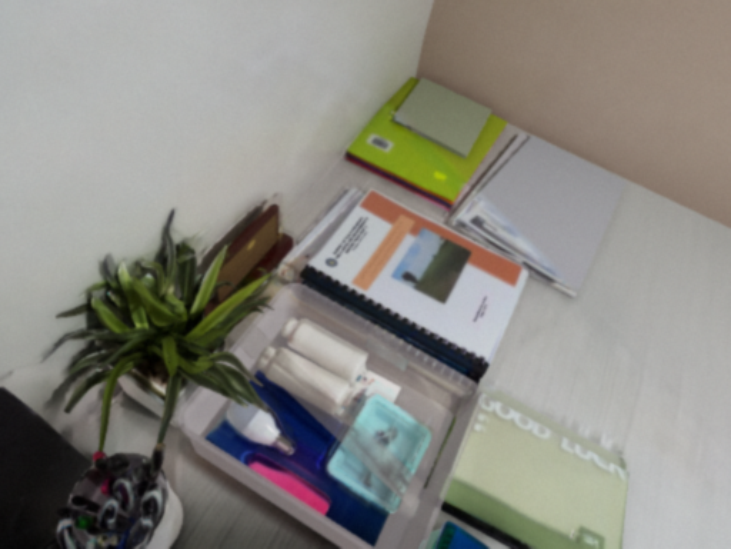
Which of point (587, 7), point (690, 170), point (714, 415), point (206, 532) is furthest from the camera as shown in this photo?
point (690, 170)

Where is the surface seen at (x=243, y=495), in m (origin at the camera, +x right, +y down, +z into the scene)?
(-0.143, 0.259, 0.563)

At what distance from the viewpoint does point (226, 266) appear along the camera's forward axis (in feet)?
2.092

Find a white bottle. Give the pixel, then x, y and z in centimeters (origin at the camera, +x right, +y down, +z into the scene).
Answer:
(301, 330), at (-8.6, 7.6, 64.8)

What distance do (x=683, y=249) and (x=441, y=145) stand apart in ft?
1.708

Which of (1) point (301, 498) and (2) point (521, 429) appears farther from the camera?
(2) point (521, 429)

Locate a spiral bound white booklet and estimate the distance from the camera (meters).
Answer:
(480, 290), 0.758 meters

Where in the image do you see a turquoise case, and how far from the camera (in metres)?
[409,446], 0.603 metres

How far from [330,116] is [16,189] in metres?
0.535

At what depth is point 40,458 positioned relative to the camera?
433mm

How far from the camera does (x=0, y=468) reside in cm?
38.9

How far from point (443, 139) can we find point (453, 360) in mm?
494

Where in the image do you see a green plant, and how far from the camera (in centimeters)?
[136, 356], 49.6 centimeters

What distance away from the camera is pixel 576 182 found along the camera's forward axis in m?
0.975

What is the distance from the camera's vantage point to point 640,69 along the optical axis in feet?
2.945

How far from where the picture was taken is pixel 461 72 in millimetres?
1067

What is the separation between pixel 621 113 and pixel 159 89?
89.9 centimetres

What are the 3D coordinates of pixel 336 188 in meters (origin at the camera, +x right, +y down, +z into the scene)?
(-0.054, -0.159, 0.881)

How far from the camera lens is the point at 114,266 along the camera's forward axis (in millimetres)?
487

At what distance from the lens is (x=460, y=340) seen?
687mm

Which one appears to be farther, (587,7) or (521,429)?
(587,7)
